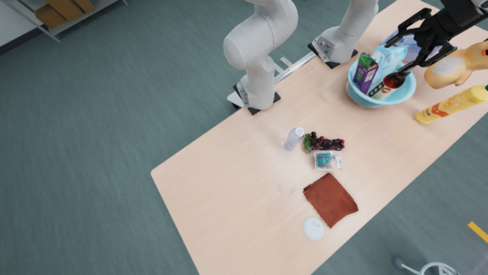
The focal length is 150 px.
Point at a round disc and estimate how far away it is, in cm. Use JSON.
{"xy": [317, 229], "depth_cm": 56.0}
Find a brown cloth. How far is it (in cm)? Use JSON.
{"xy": [340, 202], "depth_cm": 57.8}
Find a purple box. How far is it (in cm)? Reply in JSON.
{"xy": [365, 79], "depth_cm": 58.2}
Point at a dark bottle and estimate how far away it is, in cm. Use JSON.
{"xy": [387, 82], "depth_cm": 57.2}
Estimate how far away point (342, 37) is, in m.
0.680
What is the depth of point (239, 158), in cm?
68.0
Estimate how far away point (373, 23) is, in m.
0.859
